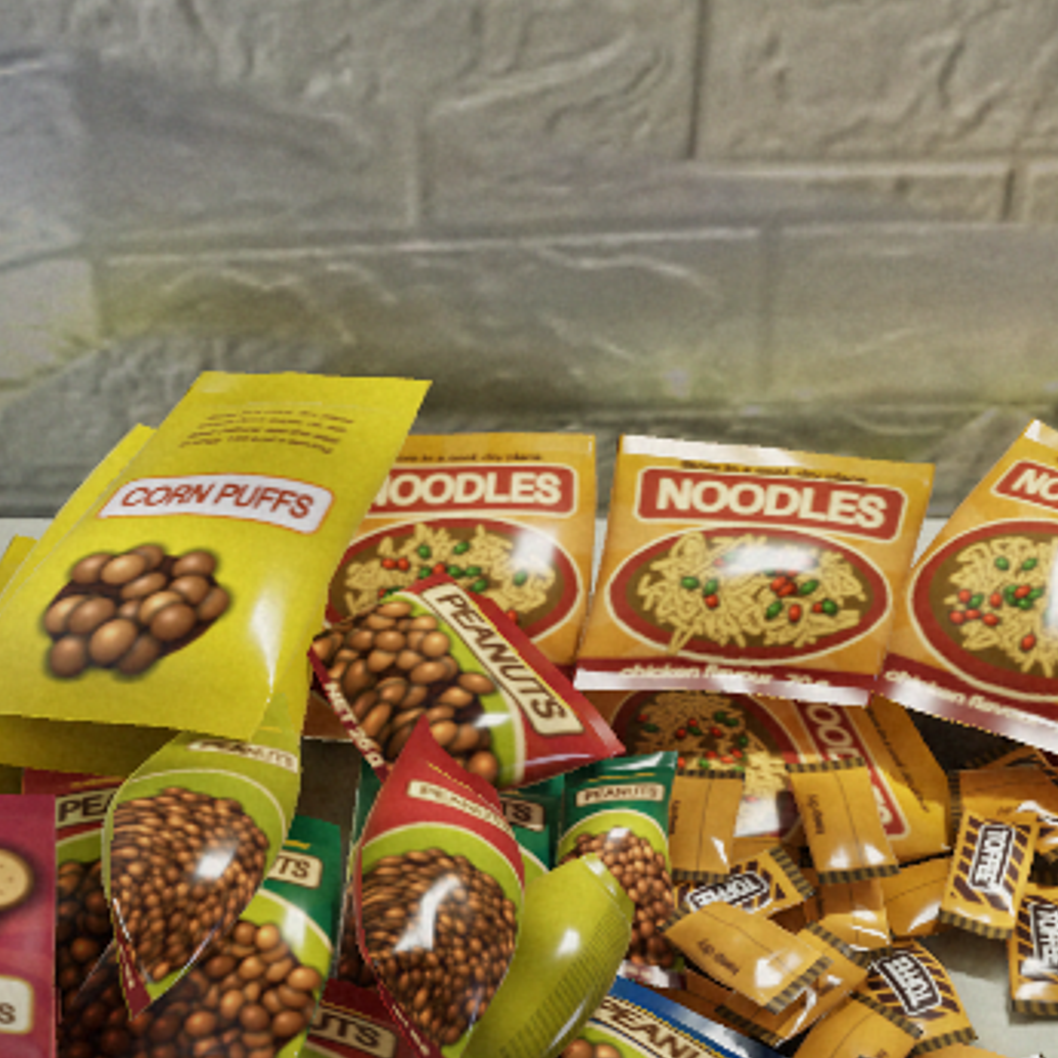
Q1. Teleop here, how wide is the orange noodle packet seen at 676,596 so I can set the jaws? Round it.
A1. About 10 centimetres

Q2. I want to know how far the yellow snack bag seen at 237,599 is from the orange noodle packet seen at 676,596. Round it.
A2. About 15 centimetres

